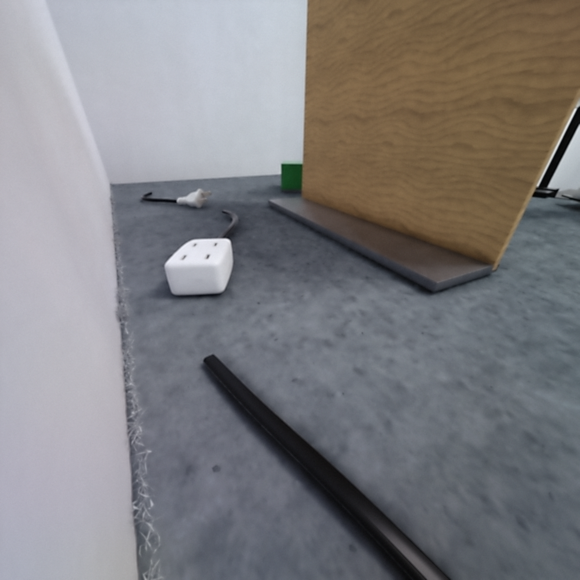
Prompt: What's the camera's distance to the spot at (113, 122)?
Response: approximately 49.1 centimetres

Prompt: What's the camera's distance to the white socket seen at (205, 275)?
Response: approximately 12.7 centimetres

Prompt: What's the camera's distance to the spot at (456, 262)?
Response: approximately 15.5 centimetres

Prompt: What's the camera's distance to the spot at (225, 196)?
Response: approximately 39.8 centimetres

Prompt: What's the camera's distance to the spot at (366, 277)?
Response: approximately 15.4 centimetres

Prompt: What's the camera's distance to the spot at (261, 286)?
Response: approximately 14.4 centimetres

